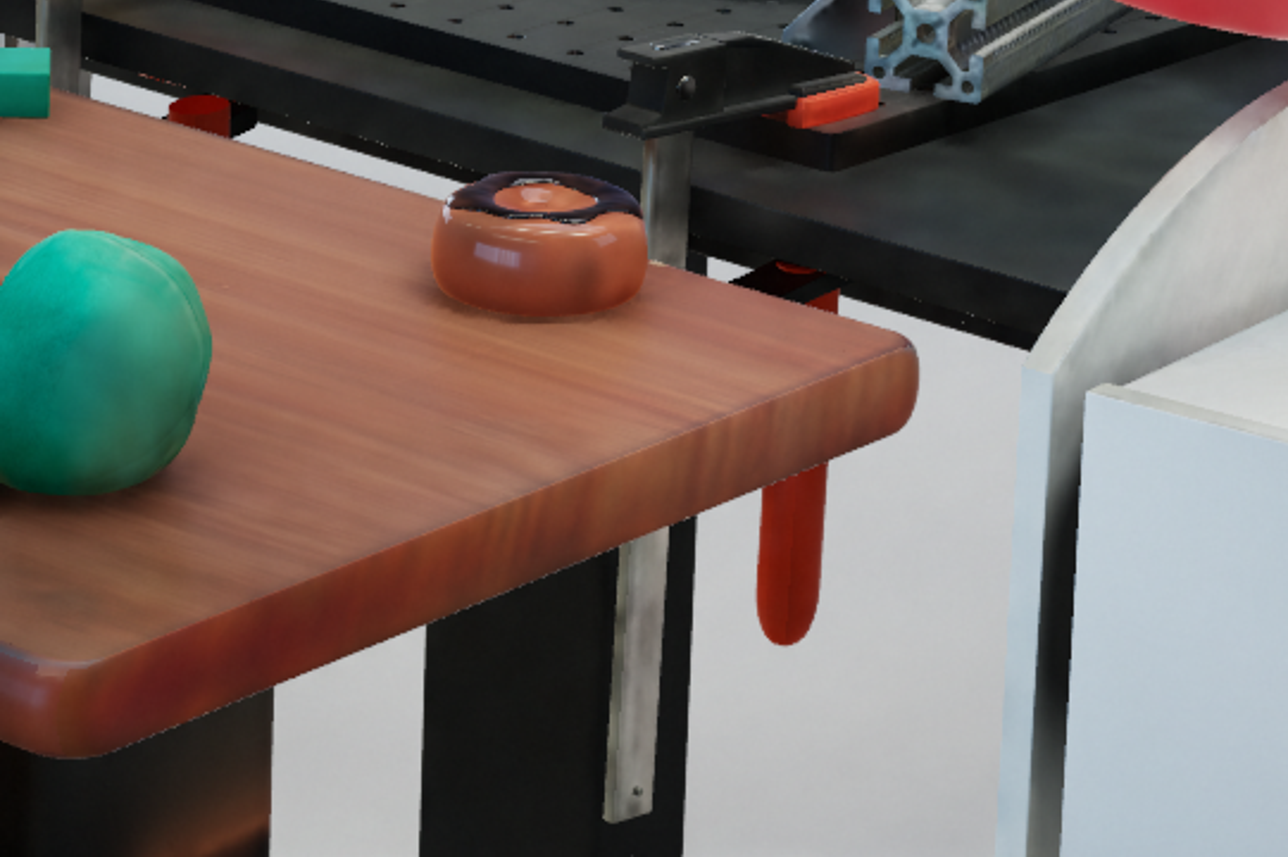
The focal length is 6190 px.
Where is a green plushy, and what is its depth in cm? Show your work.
Pixel: (98, 317)
Edges: (105, 233), (105, 492)
Size in the image = 492 - 233 = 259 px
True size ~ 6.6 cm
Depth = focal length * true size / size in the image = 6190 * 6.6 / 259 = 157.7 cm
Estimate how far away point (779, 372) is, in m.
1.685
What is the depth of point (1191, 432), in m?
1.410
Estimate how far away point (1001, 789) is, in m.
1.464
